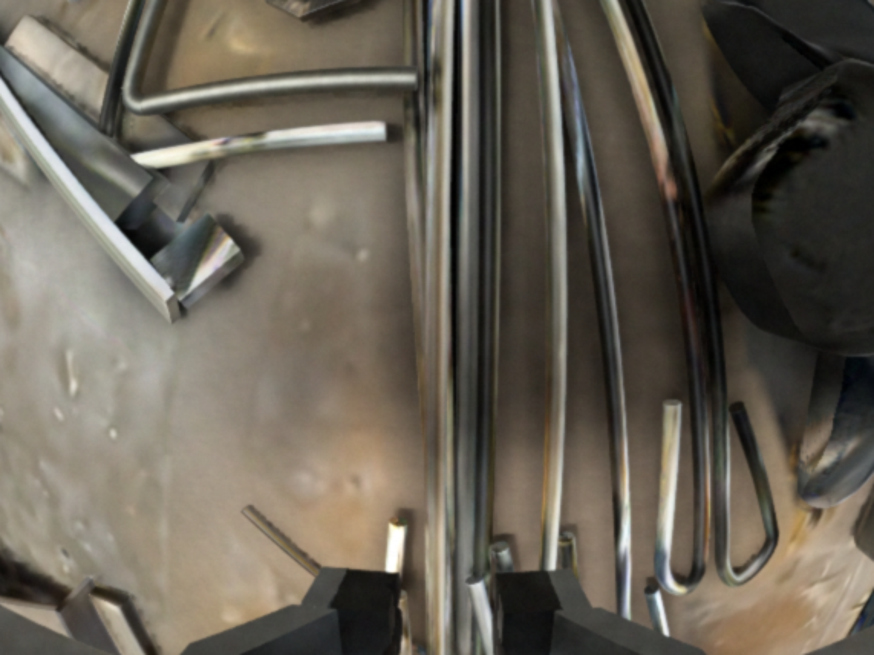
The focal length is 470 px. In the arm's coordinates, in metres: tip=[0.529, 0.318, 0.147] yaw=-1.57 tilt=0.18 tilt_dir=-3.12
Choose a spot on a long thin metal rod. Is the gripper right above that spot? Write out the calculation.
Long thin metal rod: at (437, 334)
Going straight down, the gripper lands at: (448, 478)
Gap right in the image ~ -0.003 m
Gap up in the image ~ 0.046 m
Image right, in the arm's axes = (cos(yaw), sin(yaw)) = (cos(-1.57), sin(-1.57)) = (0.001, -1.000)
Image up, in the arm's axes = (-sin(yaw), cos(yaw)) = (1.000, 0.001)
Move = gap right * image right + gap up * image up = -0.003 * (0.001, -1.000) + 0.046 * (1.000, 0.001) = (0.046, 0.003) m
Goal = tip + move = (0.529, 0.318) + (0.046, 0.003) = (0.575, 0.321) m
Length of the move = sqrt(0.046**2 + 0.003**2) = 0.046 m
Lined up (within 0.02 m)? 0.046 >= 0.02, so no
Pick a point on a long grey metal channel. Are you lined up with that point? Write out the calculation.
Long grey metal channel: at (185, 270)
Going straight down, the gripper lands at: (448, 478)
Gap right in the image ~ -0.073 m
Gap up in the image ~ 0.063 m
Image right, in the arm's axes = (cos(yaw), sin(yaw)) = (cos(-1.57), sin(-1.57)) = (0.001, -1.000)
Image up, in the arm's axes = (-sin(yaw), cos(yaw)) = (1.000, 0.001)
Move = gap right * image right + gap up * image up = -0.073 * (0.001, -1.000) + 0.063 * (1.000, 0.001) = (0.063, 0.073) m
Goal = tip + move = (0.529, 0.318) + (0.063, 0.073) = (0.592, 0.391) m
Length of the move = sqrt(0.063**2 + 0.073**2) = 0.096 m
Lined up (within 0.02 m)? 0.096 >= 0.02, so no
